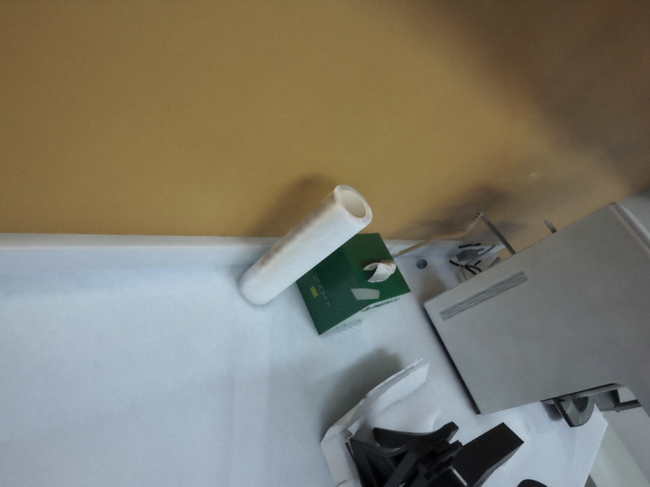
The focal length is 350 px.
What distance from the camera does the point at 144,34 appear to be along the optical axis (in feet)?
0.707

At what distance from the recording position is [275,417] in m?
0.433

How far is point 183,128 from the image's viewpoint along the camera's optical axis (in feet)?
0.951

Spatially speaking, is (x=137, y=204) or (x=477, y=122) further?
(x=477, y=122)

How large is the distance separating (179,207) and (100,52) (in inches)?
7.25

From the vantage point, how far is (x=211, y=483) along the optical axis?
0.352 m

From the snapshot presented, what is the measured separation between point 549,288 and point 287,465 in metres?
0.501

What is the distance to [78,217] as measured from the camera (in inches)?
13.08

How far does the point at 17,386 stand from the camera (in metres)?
0.298

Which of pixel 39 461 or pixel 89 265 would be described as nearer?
pixel 39 461

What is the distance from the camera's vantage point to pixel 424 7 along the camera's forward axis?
0.280m

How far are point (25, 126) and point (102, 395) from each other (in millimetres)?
249

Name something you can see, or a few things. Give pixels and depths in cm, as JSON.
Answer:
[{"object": "white paper towel roll", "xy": [284, 266], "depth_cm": 44.1}, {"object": "tissue", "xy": [388, 267], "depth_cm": 49.9}]

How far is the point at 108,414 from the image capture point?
0.329 m

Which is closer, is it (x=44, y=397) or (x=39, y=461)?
(x=39, y=461)

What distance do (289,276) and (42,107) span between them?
29.8cm

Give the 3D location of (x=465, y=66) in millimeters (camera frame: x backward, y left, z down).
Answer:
(-360, -142, -181)

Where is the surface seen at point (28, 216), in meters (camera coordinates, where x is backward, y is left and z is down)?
(-0.306, 0.267, -0.024)
